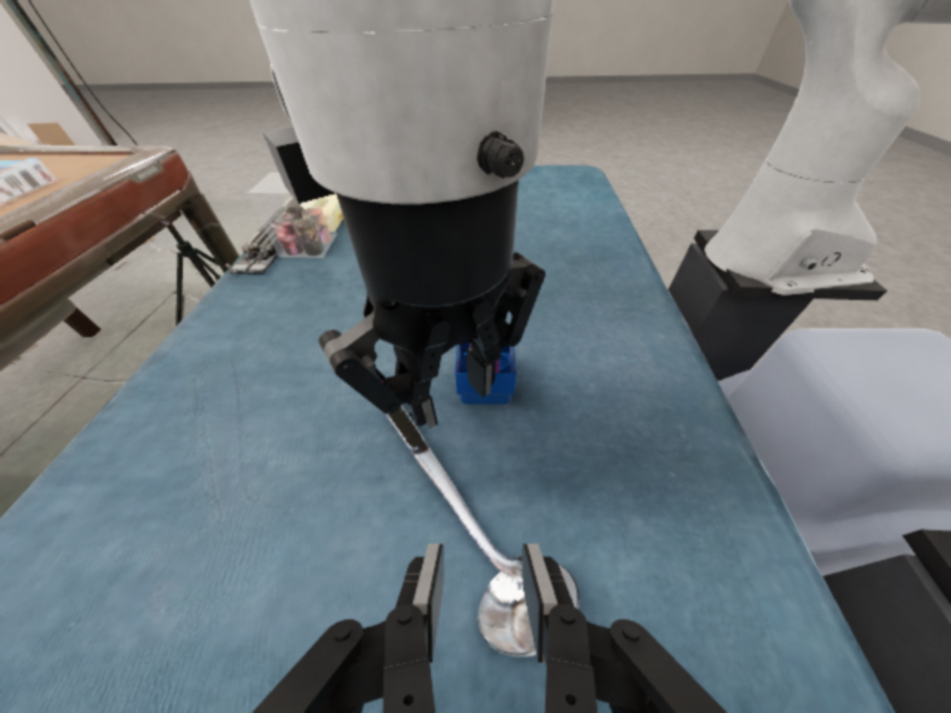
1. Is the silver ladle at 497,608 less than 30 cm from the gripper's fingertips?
Yes.
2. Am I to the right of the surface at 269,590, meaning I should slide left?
Yes.
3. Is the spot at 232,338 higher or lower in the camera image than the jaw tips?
Higher.
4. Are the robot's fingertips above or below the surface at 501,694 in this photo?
Above.
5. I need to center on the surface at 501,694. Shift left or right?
Right.
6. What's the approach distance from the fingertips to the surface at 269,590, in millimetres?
About 115 mm.
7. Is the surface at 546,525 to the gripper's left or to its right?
Right.
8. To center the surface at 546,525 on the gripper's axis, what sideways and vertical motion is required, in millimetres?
59 mm to the right / 65 mm down.
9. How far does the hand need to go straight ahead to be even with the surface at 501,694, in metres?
About 0.07 m.
